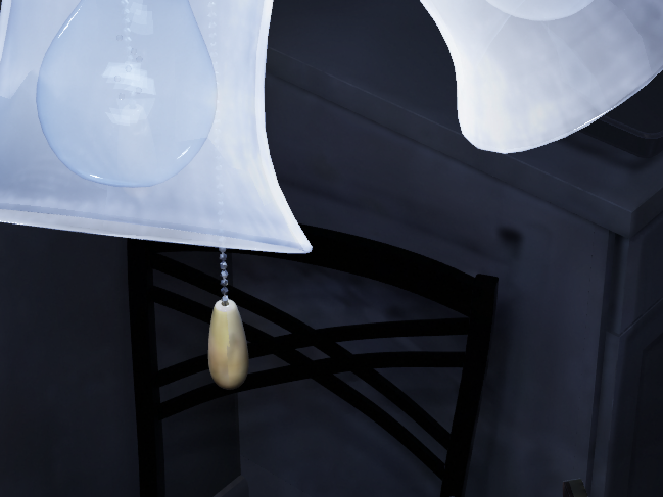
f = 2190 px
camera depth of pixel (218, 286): 2.60 meters
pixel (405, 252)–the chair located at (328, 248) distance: 0.10 meters
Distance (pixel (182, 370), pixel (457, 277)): 0.39 meters
